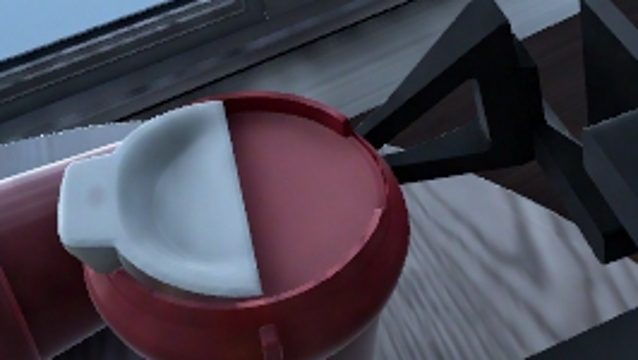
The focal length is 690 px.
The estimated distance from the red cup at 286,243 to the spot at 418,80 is 0.082 m.
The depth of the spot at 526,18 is 0.635 m.
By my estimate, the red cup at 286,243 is 0.167 m from the camera.
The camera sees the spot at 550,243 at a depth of 0.330 m.
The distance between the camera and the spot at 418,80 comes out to 0.221 m.
